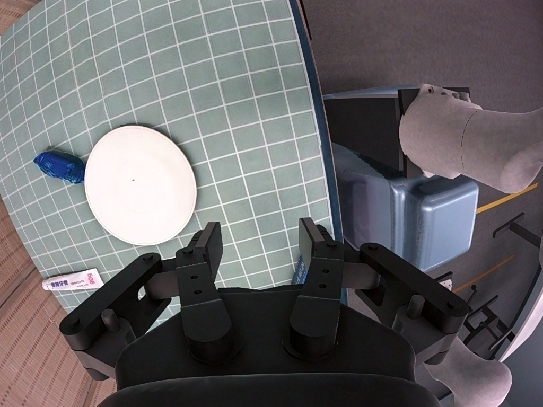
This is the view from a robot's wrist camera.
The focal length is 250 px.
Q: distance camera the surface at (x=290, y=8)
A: It's about 31.2 centimeters away.
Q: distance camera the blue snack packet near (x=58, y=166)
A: It's about 31.2 centimeters away.
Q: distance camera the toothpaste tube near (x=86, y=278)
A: It's about 42.3 centimeters away.
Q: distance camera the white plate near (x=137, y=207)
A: It's about 39.4 centimeters away.
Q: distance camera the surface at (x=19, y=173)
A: It's about 32.5 centimeters away.
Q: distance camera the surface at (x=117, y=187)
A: It's about 37.6 centimeters away.
